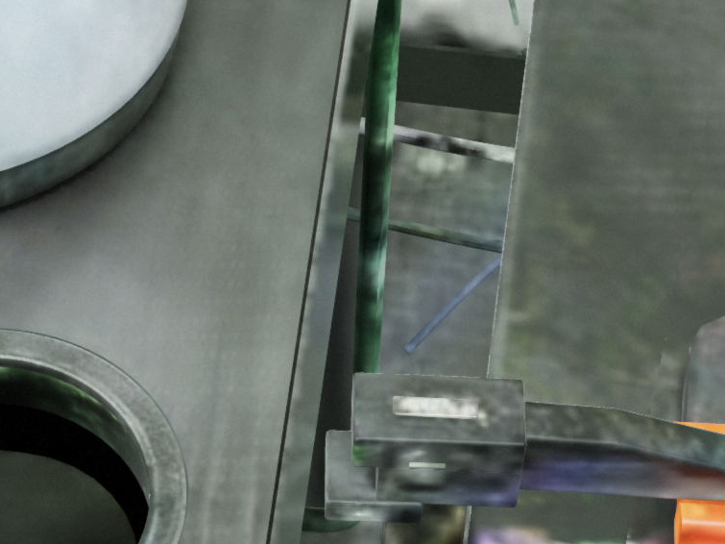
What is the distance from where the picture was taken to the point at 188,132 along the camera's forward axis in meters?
0.703

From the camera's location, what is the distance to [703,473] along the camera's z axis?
23.60 inches

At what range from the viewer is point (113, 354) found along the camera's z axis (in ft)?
2.171

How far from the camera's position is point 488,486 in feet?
1.958

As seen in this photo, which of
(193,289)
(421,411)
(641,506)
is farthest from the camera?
(193,289)

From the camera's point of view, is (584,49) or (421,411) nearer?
(421,411)

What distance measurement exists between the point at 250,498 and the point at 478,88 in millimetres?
1079

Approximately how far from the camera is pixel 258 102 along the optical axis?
2.331 ft

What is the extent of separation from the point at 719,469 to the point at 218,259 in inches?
5.49

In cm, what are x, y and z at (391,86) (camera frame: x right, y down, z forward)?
(1.2, -7.8, 126.0)

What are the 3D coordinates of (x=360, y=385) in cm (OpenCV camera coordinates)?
(0.0, 2.3, 59.1)

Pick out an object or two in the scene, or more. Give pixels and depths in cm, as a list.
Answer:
- orange handled clamp (481, 438): 58.5 cm

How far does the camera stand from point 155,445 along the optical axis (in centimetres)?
64.6

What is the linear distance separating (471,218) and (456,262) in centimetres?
3.3

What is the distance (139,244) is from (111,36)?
49 millimetres

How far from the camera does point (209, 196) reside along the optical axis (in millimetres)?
692

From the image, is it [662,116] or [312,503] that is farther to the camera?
[312,503]

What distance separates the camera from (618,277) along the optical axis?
66.9 cm
